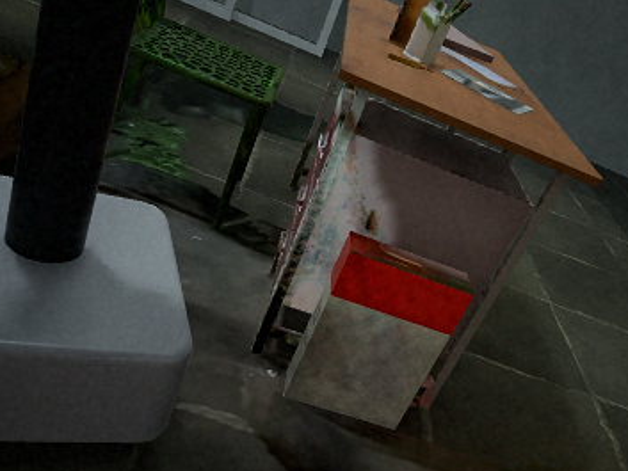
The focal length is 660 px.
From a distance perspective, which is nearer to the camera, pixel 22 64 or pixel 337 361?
pixel 337 361

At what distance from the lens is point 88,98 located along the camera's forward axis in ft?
3.46

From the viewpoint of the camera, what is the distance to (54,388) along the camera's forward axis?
3.440 feet

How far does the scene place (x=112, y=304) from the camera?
1149 mm

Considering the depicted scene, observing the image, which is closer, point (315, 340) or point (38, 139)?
point (38, 139)

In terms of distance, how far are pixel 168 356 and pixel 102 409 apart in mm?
141

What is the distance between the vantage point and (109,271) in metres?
1.23

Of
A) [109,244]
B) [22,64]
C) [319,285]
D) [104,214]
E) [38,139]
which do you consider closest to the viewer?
[38,139]

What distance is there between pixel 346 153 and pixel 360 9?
2.224 ft

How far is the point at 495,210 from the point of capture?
140.1 centimetres

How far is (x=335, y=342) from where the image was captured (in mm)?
1402

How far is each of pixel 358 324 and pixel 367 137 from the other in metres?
0.39

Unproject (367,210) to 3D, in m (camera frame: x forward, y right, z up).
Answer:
(1.420, 0.116, 0.053)

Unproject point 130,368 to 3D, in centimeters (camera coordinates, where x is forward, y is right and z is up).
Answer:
(106.8, -28.9, -21.2)

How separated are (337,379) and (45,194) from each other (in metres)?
0.70

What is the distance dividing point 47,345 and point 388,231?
0.72 meters

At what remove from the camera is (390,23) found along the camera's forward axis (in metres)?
1.86

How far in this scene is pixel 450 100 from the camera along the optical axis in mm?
1326

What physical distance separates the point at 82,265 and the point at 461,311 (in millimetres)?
735

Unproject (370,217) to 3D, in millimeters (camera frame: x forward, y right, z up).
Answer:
(1427, 124, 38)

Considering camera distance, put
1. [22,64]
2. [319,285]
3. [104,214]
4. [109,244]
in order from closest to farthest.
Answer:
[109,244], [104,214], [319,285], [22,64]

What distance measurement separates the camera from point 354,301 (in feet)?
4.44
